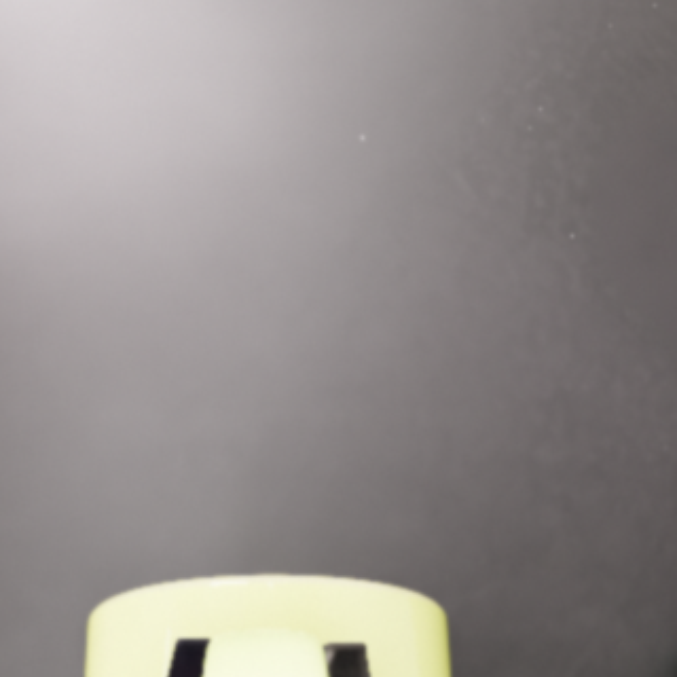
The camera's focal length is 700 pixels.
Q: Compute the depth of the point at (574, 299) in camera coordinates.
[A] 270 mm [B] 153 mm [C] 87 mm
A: [A] 270 mm
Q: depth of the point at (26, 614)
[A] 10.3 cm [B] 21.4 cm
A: [B] 21.4 cm
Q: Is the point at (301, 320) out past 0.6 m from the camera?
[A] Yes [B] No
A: [B] No
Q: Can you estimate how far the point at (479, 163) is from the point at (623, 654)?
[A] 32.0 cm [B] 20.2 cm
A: [B] 20.2 cm
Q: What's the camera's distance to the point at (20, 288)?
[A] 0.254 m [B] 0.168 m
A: [A] 0.254 m
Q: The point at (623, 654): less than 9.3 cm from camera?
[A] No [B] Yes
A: [A] No
